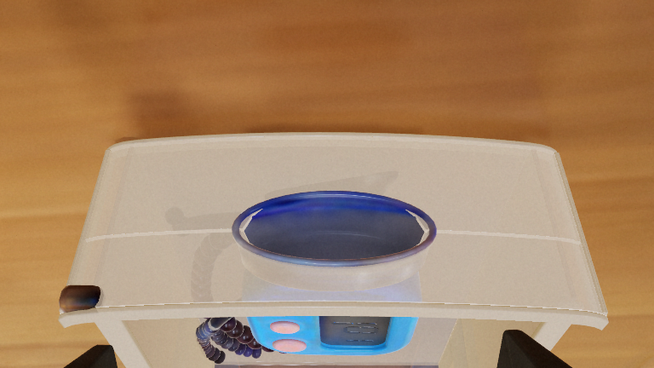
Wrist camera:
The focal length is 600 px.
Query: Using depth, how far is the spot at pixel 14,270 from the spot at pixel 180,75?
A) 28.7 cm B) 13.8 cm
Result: B
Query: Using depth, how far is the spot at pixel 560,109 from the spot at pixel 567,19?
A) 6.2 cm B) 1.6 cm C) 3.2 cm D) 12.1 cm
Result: C
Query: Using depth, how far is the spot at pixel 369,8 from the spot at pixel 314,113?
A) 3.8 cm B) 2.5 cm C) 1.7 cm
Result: A
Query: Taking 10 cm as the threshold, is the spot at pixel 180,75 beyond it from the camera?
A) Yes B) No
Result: A
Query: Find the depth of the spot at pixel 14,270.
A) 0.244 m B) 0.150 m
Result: A
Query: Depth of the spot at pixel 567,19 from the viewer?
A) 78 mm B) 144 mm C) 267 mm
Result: B
